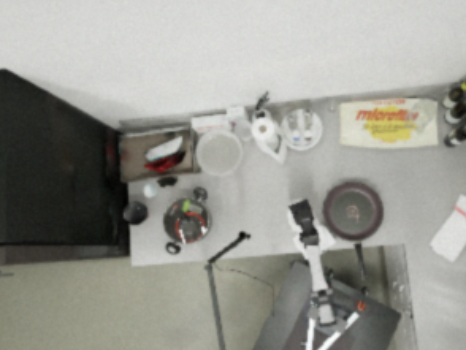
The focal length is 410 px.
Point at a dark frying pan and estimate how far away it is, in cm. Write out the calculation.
Pixel: (362, 216)
Endpoints: (341, 239), (383, 210)
Apparent size = sqrt((383 - 341)^2 + (239 - 210)^2) = 51 px
Actual size: about 26.5 cm
Depth = focal length * actual size / apparent size = 410 * 26.5 / 51 = 213.0 cm
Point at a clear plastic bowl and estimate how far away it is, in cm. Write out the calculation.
Pixel: (222, 155)
Endpoints: (195, 152), (242, 152)
Apparent size = 242 - 195 = 47 px
Actual size: about 25.7 cm
Depth = focal length * actual size / apparent size = 410 * 25.7 / 47 = 224.2 cm
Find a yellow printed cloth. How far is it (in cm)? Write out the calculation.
Pixel: (371, 130)
Endpoints: (386, 100), (389, 148)
Apparent size = sqrt((389 - 386)^2 + (148 - 100)^2) = 48 px
Actual size: about 26.7 cm
Depth = focal length * actual size / apparent size = 410 * 26.7 / 48 = 228.1 cm
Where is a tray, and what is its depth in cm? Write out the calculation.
Pixel: (145, 141)
Endpoints: (119, 159), (193, 149)
Apparent size = sqrt((193 - 119)^2 + (159 - 149)^2) = 75 px
Actual size: about 41.2 cm
Depth = focal length * actual size / apparent size = 410 * 41.2 / 75 = 225.2 cm
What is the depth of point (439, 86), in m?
2.126
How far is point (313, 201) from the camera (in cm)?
221.8
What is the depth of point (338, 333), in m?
2.065
